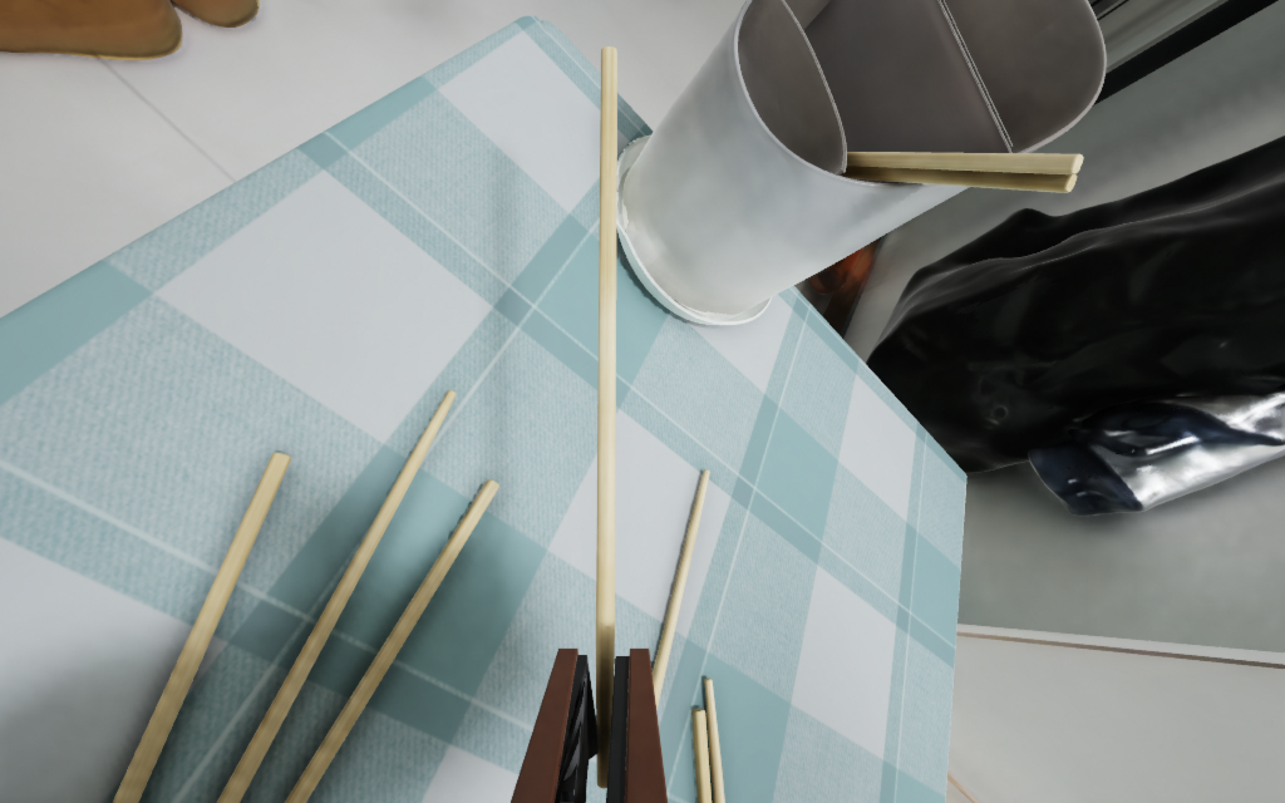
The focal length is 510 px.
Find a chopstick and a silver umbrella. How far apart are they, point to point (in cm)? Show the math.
Chopstick: at (605, 693), depth ≈ 11.8 cm
Silver umbrella: at (1227, 423), depth ≈ 35.7 cm
Difference in the image plane ≈ 42.4 cm
Depth difference = 35.7 - 11.8 = 23.9 cm
Distance = √(difference in the image plane² + depth difference²) = √(42.4² + 23.9²) = 48.7 cm
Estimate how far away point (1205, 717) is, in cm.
43.0
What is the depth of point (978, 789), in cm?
82.4
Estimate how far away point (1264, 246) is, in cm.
34.1
